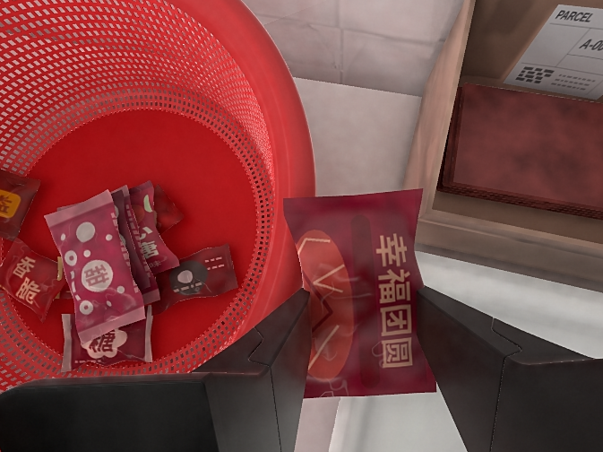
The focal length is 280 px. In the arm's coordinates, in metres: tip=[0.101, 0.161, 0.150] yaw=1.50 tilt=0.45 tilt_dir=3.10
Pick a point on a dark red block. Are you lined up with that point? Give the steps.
Dark red block: pixel (504, 127)
Spot straight below the gripper: (346, 284)
Gap right in the image ≈ 0.136 m
Gap up in the image ≈ 0.122 m
Image right, in the arm's axes = (cos(yaw), sin(yaw)) = (cos(1.50), sin(1.50)) = (0.071, 0.997)
Image up, in the arm's axes = (-sin(yaw), cos(yaw)) = (-0.997, 0.071)
Move = gap right × image right + gap up × image up = 0.136 × (0.071, 0.997) + 0.122 × (-0.997, 0.071) = (-0.112, 0.144) m
New position = tip + move = (0.101, 0.161) + (-0.112, 0.144) = (-0.011, 0.305) m
Distance to move = √((-0.112)² + 0.144²) = 0.182 m
Lined up (within 0.02 m)? 0.182 ≥ 0.02, so no
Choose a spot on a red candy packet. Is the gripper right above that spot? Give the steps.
Red candy packet: pixel (210, 265)
Spot straight below the gripper: (346, 284)
Gap right in the image ≈ -0.112 m
Gap up in the image ≈ 0.021 m
Image right, in the arm's axes = (cos(yaw), sin(yaw)) = (cos(1.50), sin(1.50)) = (0.071, 0.997)
Image up, in the arm's axes = (-sin(yaw), cos(yaw)) = (-0.997, 0.071)
Move = gap right × image right + gap up × image up = -0.112 × (0.071, 0.997) + 0.021 × (-0.997, 0.071) = (-0.029, -0.110) m
New position = tip + move = (0.101, 0.161) + (-0.029, -0.110) = (0.072, 0.051) m
Distance to move = √((-0.029)² + (-0.110)²) = 0.114 m
Lined up (within 0.02 m)? 0.114 ≥ 0.02, so no
